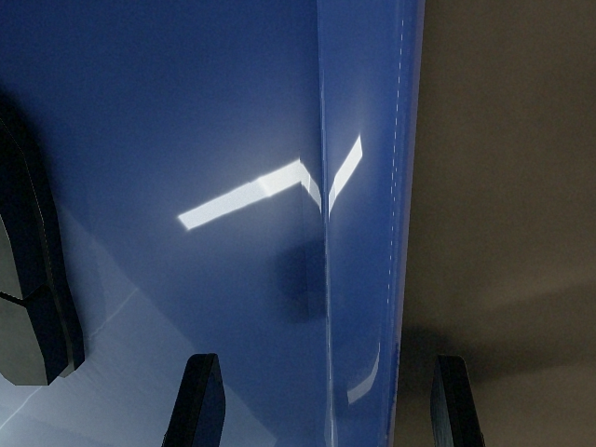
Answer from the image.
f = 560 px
What left-right shift would put the TCP in line with point 264,205?
left 0.6 in
Which way, and how far, should the hand shift sideways to be centered on point 216,179?
left 1.0 in
How far apart are the fingertips and point 144,101?
3.0 in
Along the approach vector, what's the offset from the TCP to point 216,179?
0.7 in
Along the line the hand is pointing, how far ahead of the fingertips does point 264,205 lie?
0.6 in
